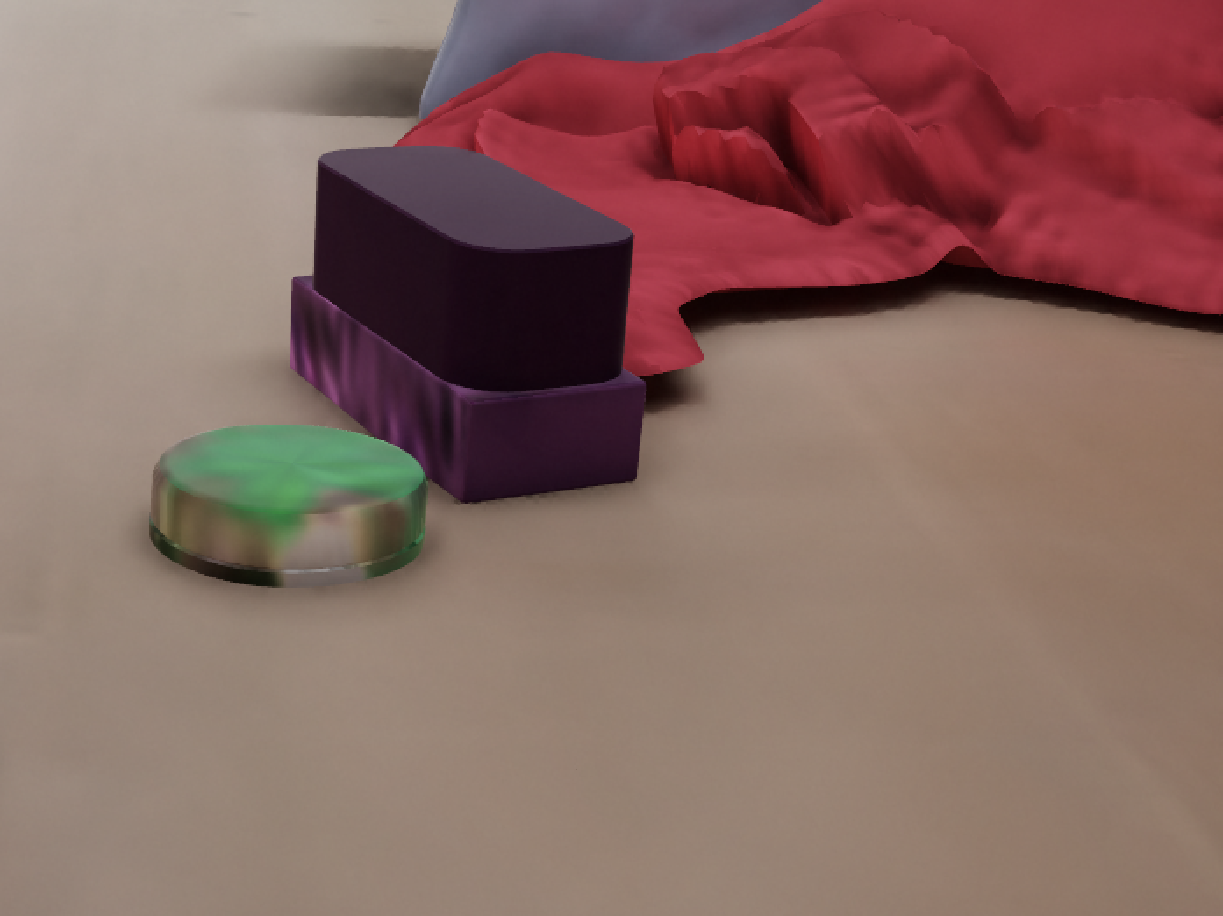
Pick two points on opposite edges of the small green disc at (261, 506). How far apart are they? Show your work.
Real span: about 3.6 cm
Edges: (151, 506), (425, 506)
Span in the image = 425 - 151 = 274 px
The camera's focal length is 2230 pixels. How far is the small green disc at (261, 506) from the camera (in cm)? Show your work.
Distance from the camera = focal length * real span / span in the image = 2230 * 3.6 / 274 = 29.3 cm
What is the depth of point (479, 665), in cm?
26.8
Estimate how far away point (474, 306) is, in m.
0.31
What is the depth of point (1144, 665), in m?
0.28
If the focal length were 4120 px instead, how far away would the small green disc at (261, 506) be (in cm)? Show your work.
Distance from the camera = focal length * real span / span in the image = 4120 * 3.6 / 274 = 54.1 cm
